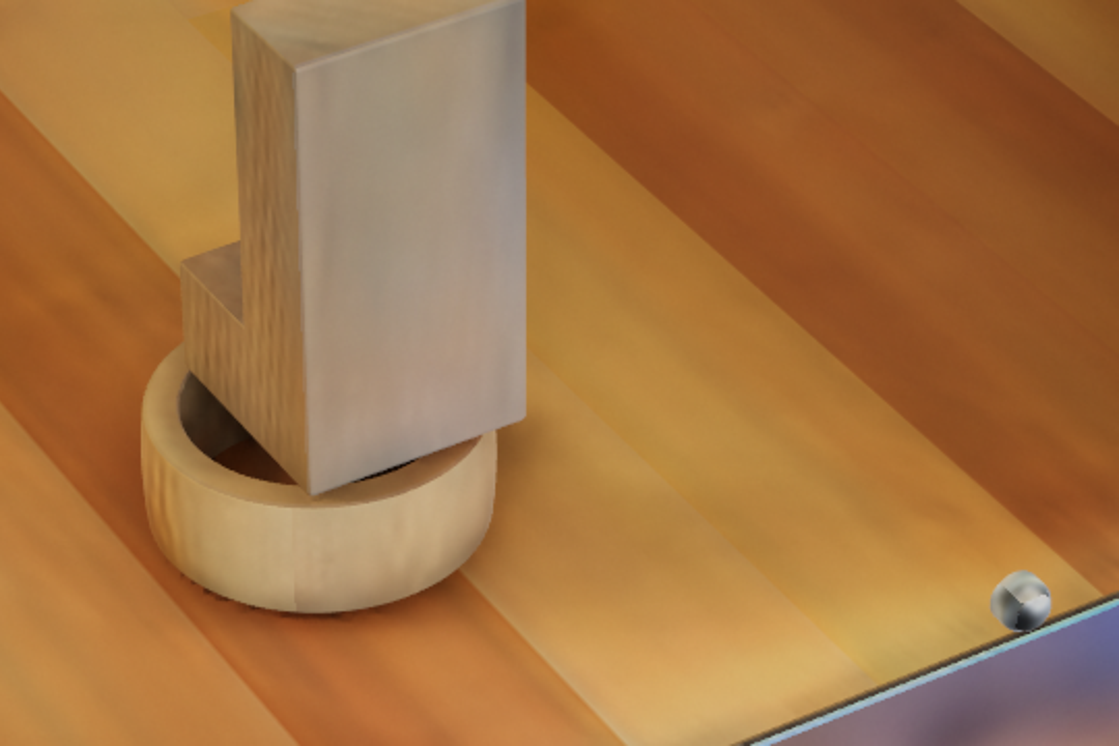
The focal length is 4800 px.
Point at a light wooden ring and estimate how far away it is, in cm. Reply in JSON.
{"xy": [369, 550], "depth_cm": 53.2}
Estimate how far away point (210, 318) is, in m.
0.54
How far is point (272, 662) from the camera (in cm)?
53.1
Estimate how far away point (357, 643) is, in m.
0.53
